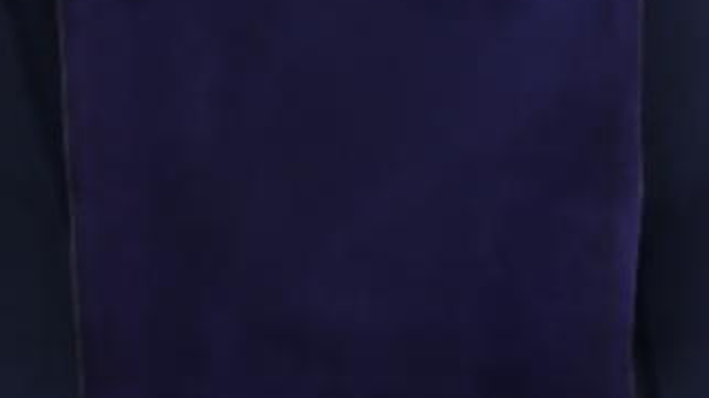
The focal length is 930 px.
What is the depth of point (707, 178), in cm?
13.1
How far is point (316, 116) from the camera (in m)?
0.078
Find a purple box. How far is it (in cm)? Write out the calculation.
Pixel: (441, 54)
Edges: (68, 183), (641, 183)
Apparent size = 641 − 68 = 573 px
Real size ≈ 4.8 cm
Depth = focal length × real size ÷ apparent size = 930 × 4.8 ÷ 573 = 7.8 cm
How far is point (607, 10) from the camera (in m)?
0.077
